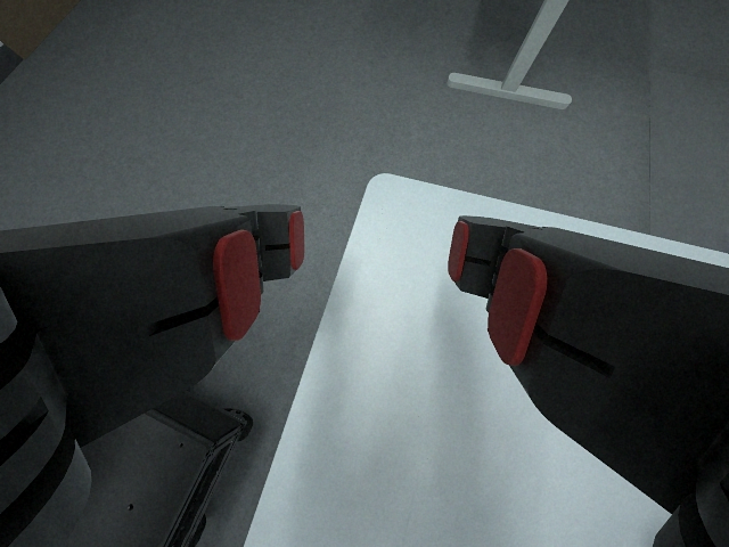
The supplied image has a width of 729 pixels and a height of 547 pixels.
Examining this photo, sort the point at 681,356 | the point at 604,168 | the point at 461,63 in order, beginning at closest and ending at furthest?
the point at 681,356 → the point at 604,168 → the point at 461,63

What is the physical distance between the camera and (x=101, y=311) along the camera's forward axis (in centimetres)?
4.7

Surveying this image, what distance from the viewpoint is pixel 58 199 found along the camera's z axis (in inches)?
48.46

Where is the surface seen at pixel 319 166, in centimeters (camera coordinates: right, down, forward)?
(-23.4, -55.3, 124.3)

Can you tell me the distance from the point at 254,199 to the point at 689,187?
6.956ft

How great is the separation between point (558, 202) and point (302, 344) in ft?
4.479

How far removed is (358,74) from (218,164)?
959mm

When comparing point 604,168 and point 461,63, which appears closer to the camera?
point 604,168

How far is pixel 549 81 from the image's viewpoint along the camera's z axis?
1358mm

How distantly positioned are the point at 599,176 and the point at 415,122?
95.9cm

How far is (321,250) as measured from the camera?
3.668 ft

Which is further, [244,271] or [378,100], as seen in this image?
[378,100]

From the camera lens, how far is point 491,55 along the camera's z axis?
1424mm

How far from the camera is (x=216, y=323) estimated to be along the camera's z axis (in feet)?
0.225

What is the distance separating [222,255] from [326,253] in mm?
1060

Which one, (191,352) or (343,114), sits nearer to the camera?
(191,352)

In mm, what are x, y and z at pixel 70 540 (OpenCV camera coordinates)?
(-628, 570, 510)

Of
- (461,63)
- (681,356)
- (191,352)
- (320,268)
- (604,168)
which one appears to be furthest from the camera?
(461,63)

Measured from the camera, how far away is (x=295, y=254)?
140 millimetres

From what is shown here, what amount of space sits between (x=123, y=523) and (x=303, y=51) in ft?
7.006

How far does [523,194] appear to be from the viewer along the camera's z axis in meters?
1.169

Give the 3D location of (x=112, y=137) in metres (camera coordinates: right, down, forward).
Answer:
(-1.405, -0.758, 1.332)

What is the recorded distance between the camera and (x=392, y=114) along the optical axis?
132.3 centimetres
